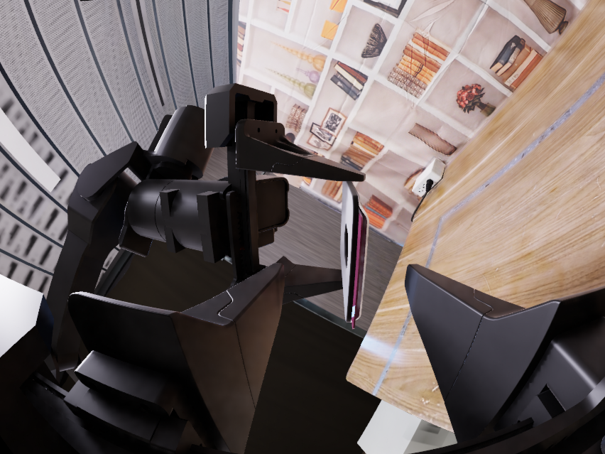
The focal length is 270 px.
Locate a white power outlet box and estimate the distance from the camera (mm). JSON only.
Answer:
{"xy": [436, 174], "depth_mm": 771}

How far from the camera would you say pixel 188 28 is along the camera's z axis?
121.2 cm

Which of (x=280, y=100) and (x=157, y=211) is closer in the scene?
(x=157, y=211)

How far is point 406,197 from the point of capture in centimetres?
99.4

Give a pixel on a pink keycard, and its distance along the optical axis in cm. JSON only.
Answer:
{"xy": [359, 234], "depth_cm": 10.4}

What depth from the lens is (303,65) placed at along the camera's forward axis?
0.757m

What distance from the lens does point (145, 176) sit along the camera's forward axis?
234 millimetres

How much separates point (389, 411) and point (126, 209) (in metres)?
1.555

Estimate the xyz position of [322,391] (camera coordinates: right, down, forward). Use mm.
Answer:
(120, 1167, 1661)

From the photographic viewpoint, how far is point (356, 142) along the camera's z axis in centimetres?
91.7

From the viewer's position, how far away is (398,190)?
99.3 cm

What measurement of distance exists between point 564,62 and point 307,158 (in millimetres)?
584

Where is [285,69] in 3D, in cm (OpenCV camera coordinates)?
(-6.6, -53.0, 79.8)

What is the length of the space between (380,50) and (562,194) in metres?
0.585

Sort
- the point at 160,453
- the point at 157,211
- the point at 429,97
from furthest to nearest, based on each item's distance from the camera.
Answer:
the point at 429,97
the point at 157,211
the point at 160,453

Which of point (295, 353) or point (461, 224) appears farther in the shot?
point (295, 353)

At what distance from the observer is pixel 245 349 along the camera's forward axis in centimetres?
6.4

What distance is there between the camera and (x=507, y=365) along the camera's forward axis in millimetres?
43

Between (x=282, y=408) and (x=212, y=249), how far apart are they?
6.173 feet
